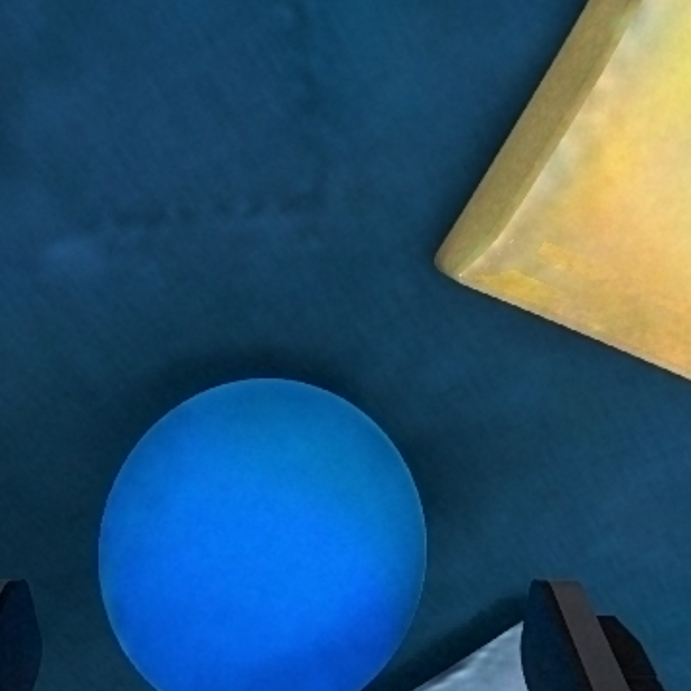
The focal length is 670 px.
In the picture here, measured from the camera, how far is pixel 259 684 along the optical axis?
0.356ft

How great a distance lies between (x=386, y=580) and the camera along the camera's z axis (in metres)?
0.115

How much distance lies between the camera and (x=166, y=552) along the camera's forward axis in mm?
108

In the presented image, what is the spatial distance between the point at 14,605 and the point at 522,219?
105 millimetres

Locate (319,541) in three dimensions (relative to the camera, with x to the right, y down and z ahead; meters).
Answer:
(-0.004, 0.031, 0.108)

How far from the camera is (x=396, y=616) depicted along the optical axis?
118 millimetres

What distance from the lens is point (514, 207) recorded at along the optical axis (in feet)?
0.374

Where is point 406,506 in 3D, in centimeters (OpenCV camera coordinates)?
(1.1, 2.9, 12.3)

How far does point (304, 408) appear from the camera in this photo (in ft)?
0.402

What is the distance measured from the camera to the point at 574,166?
0.359 feet

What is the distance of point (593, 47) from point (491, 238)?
35 mm

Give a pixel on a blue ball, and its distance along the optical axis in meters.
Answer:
(267, 608), 0.105 meters

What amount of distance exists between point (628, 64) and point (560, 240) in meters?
0.029

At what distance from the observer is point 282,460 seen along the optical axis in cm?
11.2
